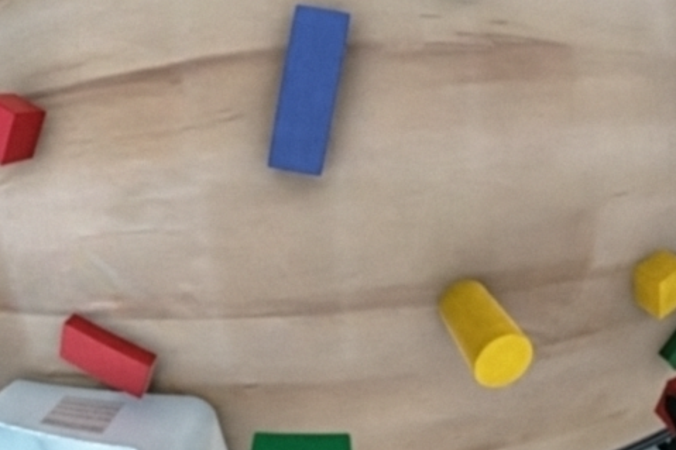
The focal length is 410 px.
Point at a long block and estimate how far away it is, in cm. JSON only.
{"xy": [316, 79], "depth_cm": 17.6}
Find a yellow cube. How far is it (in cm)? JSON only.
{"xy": [671, 288], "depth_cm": 18.7}
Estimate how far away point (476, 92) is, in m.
0.192
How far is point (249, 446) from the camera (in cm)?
24.1
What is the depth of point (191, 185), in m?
0.202
